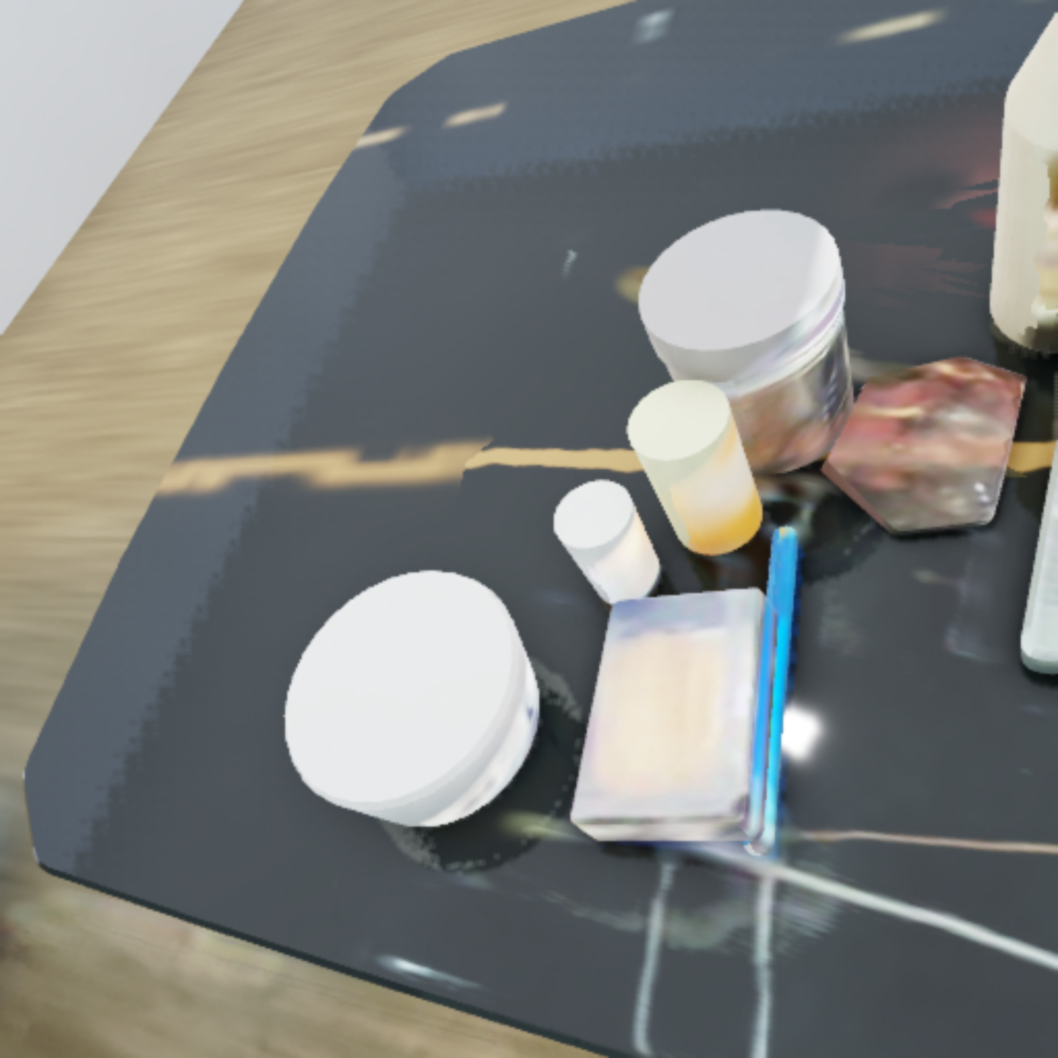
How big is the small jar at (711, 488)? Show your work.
Actual size ≈ 8.7 cm
Opposite edges: (661, 386), (740, 545)
Size in the image = √((740 − 661)² + (545 − 386)²) = 178 px
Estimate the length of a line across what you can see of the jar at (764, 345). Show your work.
Actual size ≈ 12.5 cm
Opposite edges: (714, 221), (811, 462)
Size in the image = √((811 − 714)² + (462 − 221)²) = 260 px
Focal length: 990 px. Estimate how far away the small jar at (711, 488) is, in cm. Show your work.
Distance = focal length × actual size / size in the image = 990 × 8.7 / 178 = 48.4 cm
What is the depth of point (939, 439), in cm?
45.3
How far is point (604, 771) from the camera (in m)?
0.41
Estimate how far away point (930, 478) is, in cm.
44.5
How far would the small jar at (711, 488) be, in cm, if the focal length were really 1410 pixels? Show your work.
Distance = focal length × actual size / size in the image = 1410 × 8.7 / 178 = 68.9 cm
